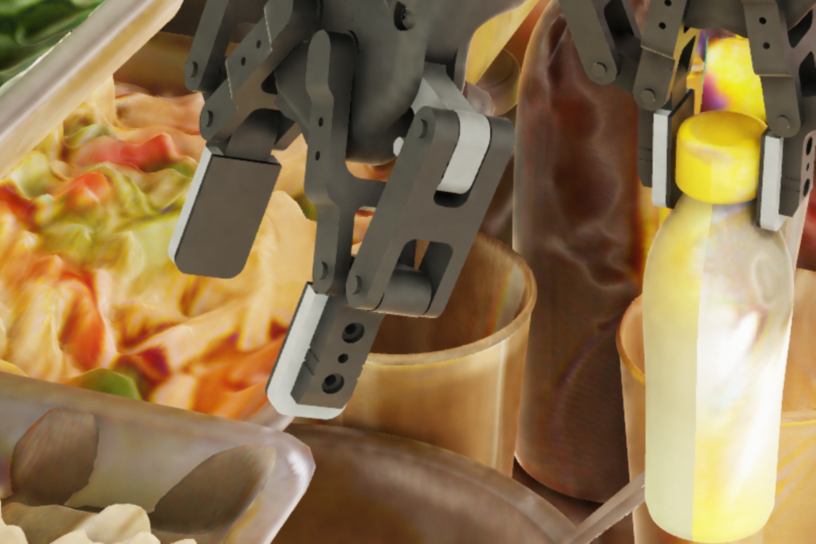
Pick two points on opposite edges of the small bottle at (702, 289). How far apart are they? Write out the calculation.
Actual size ≈ 5.2 cm
Edges: (642, 289), (793, 289)
Apparent size = 793 - 642 = 151 px
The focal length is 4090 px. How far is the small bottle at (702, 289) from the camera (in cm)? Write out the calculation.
Depth = focal length · actual size / apparent size = 4090 · 5.2 / 151 = 140.8 cm
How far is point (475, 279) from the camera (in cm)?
184.6
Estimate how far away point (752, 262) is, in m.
1.389
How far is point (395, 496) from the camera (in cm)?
175.3
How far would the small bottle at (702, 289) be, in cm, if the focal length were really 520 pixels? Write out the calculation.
Depth = focal length · actual size / apparent size = 520 · 5.2 / 151 = 17.9 cm
